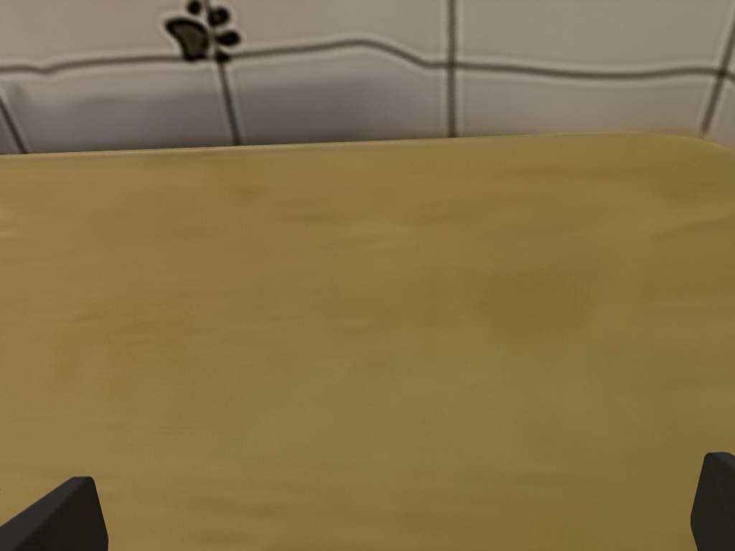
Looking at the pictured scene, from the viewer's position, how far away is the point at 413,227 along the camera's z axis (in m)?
0.340

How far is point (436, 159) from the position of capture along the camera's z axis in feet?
1.218

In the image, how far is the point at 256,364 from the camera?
293 mm

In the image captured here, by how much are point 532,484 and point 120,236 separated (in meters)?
0.208

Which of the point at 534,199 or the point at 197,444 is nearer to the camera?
the point at 197,444

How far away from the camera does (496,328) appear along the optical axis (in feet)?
0.985

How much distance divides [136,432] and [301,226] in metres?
0.118

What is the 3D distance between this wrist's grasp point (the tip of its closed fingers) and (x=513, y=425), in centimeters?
16.7

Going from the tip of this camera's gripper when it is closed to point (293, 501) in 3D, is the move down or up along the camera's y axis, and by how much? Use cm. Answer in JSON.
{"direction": "down", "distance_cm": 4.3}

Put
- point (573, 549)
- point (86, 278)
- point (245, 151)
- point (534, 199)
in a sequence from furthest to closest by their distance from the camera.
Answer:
1. point (245, 151)
2. point (534, 199)
3. point (86, 278)
4. point (573, 549)

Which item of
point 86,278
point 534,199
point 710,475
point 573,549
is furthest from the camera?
point 534,199

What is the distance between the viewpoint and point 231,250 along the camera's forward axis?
335 millimetres

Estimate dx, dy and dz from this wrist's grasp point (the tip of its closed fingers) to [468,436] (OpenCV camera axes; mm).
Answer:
(31, 24, 157)

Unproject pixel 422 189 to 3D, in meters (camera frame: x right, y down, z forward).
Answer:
(0.026, -0.040, 0.357)

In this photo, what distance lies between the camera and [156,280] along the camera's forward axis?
12.76 inches

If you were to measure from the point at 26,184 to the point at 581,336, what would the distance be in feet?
0.883

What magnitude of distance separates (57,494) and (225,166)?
286 mm

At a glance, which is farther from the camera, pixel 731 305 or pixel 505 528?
pixel 731 305

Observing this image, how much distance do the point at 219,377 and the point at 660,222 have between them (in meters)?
0.201

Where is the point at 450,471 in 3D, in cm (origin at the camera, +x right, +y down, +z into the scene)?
(2.8, 6.7, 26.0)

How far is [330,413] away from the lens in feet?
0.908

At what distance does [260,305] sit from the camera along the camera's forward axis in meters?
0.313

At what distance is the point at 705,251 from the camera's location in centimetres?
32.3

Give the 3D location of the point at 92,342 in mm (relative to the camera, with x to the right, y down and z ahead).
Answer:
(-109, 27, 303)

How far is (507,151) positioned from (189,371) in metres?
0.187

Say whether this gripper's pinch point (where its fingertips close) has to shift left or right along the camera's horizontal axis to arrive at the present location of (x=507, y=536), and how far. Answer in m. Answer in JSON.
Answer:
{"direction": "right", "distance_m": 0.041}

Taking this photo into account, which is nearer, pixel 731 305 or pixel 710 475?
pixel 710 475
